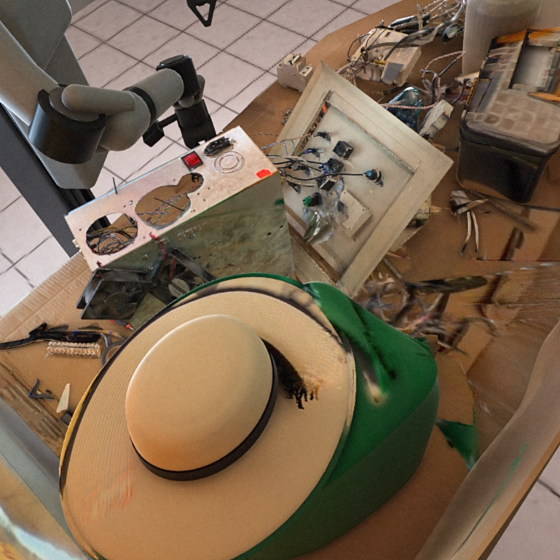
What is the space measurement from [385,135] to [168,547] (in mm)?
725

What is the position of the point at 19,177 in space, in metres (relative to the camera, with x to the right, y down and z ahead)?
(-0.584, -0.230, 1.205)

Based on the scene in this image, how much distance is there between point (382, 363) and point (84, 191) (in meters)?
1.006

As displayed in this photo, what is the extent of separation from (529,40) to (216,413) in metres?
1.047

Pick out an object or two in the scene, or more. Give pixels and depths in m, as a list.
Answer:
- black toolbox (513, 110): 1.007 m
- metal case (249, 211): 0.826 m
- off-white jar (503, 9): 1.090 m
- cream framed panel (350, 169): 1.004 m
- straw hat (202, 379): 0.494 m

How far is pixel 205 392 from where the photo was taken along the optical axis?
487 mm

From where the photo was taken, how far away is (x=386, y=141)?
94.3cm

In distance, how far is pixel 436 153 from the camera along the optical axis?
2.890ft

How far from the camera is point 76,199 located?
52.05 inches

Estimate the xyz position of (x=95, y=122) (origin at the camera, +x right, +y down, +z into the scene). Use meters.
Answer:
(-0.239, -0.203, 0.700)

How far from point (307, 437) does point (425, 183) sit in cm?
51.4

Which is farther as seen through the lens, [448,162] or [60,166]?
[60,166]

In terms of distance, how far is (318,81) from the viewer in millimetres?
1038

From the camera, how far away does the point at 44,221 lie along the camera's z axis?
4.401 ft

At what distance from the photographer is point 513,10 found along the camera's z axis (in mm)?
1090

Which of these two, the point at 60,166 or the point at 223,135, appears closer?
the point at 223,135

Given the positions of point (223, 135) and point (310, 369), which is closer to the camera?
point (310, 369)

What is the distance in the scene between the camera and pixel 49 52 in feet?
3.041
